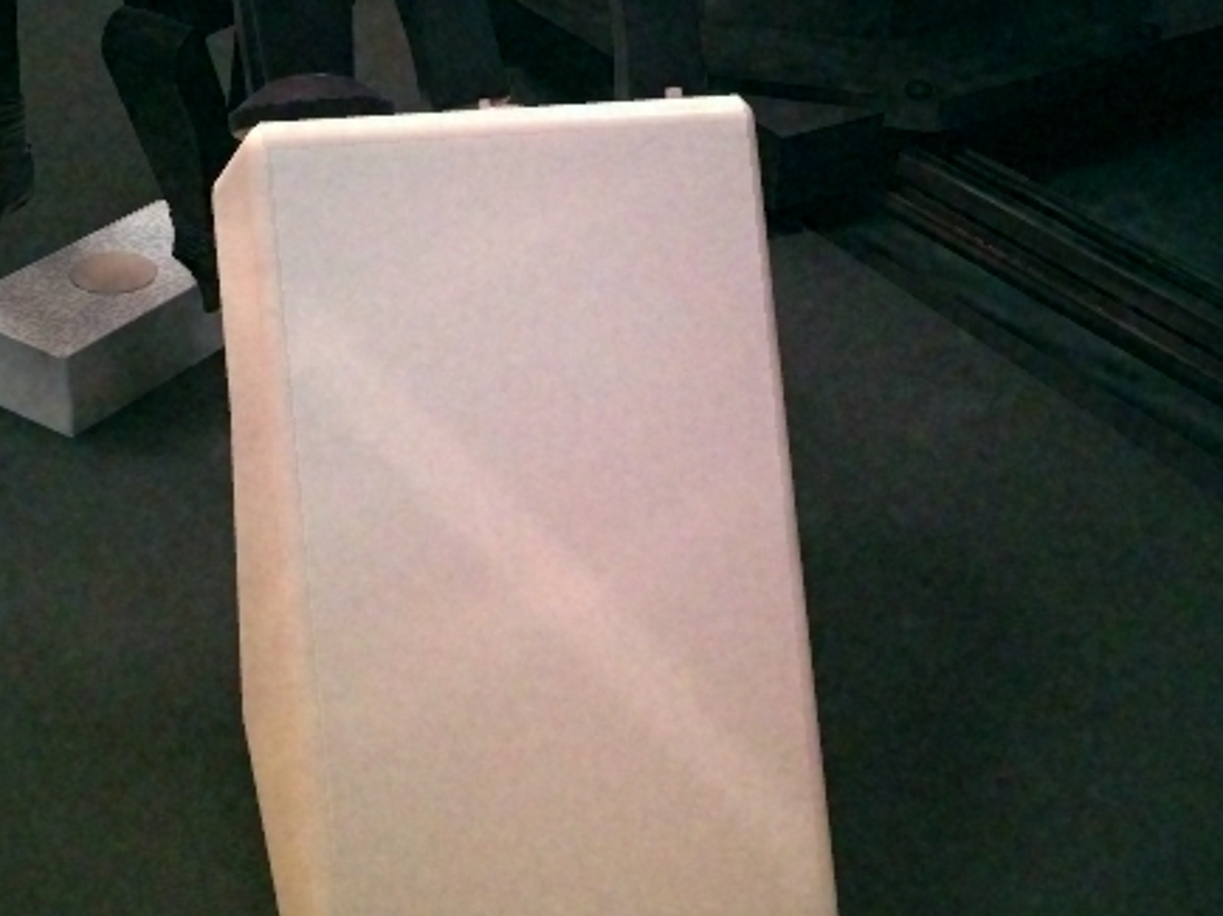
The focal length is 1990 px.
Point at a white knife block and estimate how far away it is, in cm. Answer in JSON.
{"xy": [556, 548], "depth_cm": 27.1}
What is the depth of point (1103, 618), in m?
0.406
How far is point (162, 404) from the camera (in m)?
0.455
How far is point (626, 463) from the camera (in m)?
0.273
